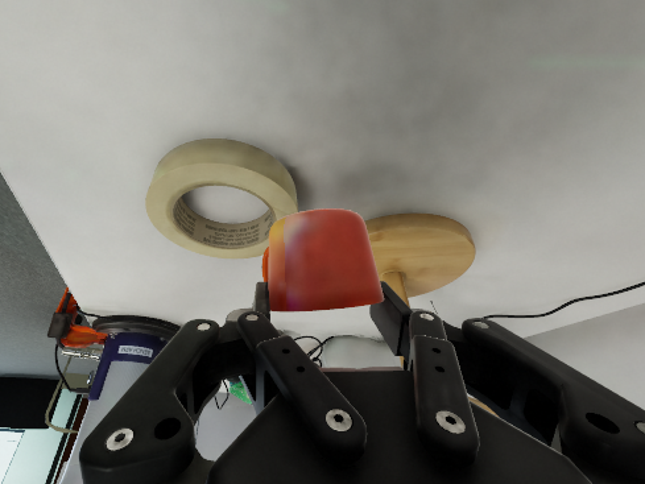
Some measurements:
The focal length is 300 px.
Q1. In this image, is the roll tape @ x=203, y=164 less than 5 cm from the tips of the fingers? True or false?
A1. False.

